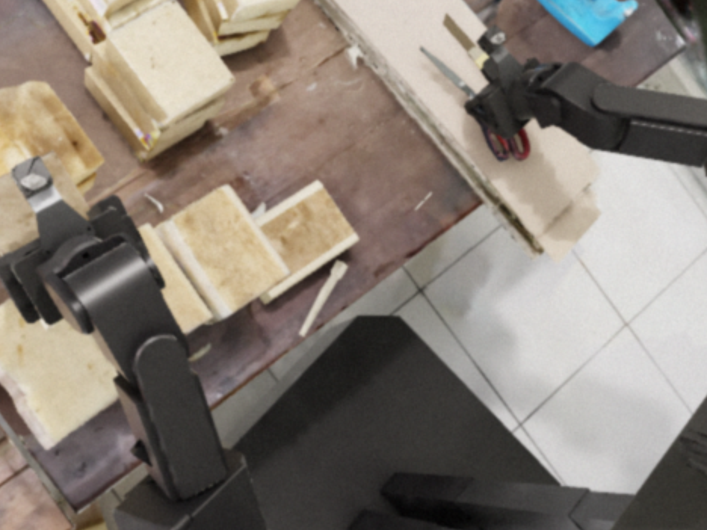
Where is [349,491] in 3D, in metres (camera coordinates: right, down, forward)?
(-0.007, 0.430, 1.700)

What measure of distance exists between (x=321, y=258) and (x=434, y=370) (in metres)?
0.686

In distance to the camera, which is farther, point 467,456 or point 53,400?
point 467,456

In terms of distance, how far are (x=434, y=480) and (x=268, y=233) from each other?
1.967 ft

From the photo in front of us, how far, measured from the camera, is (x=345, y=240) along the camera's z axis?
3.933 ft

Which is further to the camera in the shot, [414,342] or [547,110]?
[414,342]

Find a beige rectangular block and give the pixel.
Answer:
[114,82]

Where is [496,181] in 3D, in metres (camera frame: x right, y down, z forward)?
(0.207, -0.121, 1.301)

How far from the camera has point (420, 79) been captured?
129.1 centimetres

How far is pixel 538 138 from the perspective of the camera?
1.339m

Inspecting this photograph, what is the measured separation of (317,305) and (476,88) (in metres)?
0.403

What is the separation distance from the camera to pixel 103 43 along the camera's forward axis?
1099 millimetres

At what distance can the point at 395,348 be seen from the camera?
1.784 m

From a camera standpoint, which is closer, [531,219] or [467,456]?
[531,219]

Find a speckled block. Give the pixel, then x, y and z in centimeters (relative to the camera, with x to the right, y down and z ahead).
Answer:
[171, 46], at (-21.8, -26.2, 107.3)

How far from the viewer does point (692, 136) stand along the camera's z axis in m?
1.054

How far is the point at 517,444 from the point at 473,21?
2.919ft

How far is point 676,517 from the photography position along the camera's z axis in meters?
0.670

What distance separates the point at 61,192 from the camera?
0.862 meters
